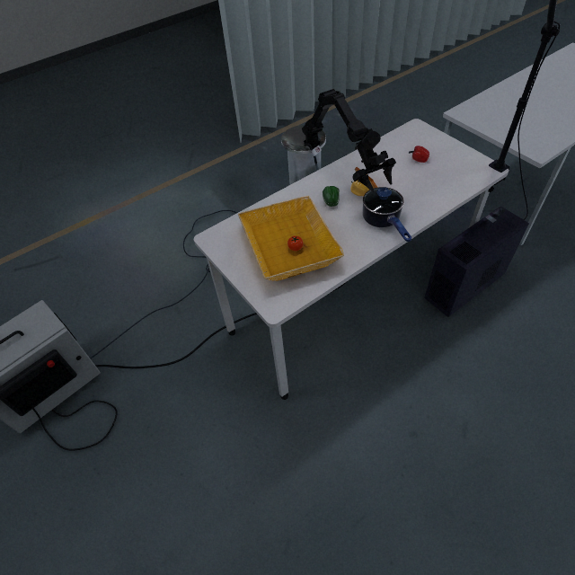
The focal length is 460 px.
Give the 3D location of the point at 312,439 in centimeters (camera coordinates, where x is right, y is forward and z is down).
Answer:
(11.7, 219.0, 72.1)

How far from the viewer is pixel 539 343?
244.3 cm

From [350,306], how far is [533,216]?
3.905ft

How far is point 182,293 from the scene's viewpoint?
2789mm

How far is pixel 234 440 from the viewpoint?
2208 millimetres

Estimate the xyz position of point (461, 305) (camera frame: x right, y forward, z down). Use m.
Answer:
(0.965, 2.567, 0.097)

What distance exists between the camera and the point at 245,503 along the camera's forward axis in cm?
203.0

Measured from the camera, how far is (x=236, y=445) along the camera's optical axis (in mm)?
2194

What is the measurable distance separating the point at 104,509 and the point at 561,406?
217.6cm

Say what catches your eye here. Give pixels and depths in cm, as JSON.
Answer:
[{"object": "black pan", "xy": [373, 221], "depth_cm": 196.6}, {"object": "control box", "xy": [50, 358], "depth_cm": 209.0}, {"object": "yellow basket", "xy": [322, 254], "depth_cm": 189.3}, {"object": "clear glass lid", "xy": [379, 202], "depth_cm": 193.4}, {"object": "computer", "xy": [468, 269], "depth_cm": 226.5}]

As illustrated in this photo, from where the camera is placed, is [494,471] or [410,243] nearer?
[494,471]

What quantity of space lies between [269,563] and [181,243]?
6.351 feet

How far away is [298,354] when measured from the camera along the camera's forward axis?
2482mm

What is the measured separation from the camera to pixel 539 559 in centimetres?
184.1

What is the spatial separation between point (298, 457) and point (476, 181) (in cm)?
152.5

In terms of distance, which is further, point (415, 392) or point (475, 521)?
point (415, 392)

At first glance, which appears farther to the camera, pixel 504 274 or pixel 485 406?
pixel 504 274

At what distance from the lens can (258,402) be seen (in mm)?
2325
